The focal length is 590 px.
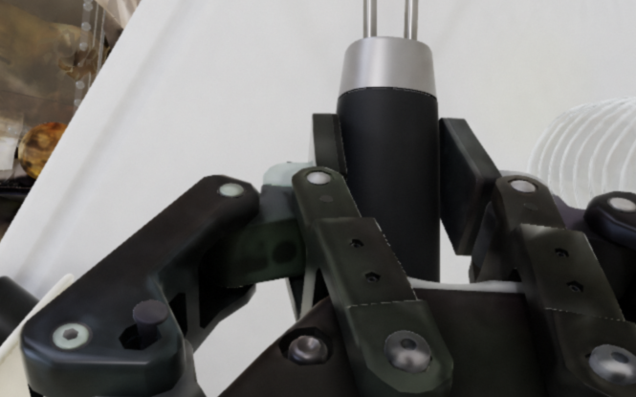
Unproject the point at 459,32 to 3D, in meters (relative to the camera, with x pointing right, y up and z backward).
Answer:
(0.062, 0.074, -0.275)

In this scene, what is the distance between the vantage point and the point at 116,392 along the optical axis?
0.079m

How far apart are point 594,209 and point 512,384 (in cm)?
5.6

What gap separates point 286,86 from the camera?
0.893 feet

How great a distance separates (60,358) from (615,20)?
27.8cm

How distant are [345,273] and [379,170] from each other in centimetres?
6.5

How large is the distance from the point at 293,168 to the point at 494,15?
0.174 m

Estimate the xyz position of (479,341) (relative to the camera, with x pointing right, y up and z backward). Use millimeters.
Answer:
(24, -22, -92)

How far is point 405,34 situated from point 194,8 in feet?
0.428

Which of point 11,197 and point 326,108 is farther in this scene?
point 11,197

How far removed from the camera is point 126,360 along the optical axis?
0.078 meters

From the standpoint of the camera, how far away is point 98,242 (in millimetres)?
272

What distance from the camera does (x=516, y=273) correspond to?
0.109 meters

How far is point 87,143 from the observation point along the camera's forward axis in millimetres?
269

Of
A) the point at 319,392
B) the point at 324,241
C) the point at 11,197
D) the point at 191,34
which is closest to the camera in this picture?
the point at 319,392

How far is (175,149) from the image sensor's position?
0.271 meters

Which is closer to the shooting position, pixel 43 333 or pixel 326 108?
pixel 43 333

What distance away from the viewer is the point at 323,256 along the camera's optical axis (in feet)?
0.324

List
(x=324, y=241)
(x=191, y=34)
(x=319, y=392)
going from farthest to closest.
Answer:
(x=191, y=34)
(x=324, y=241)
(x=319, y=392)

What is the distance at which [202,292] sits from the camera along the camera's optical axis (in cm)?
12.6

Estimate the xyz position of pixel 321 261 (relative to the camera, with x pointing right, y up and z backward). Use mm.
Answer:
(1, -11, -100)

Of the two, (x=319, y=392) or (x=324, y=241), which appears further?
(x=324, y=241)

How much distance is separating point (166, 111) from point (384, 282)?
20.1 cm
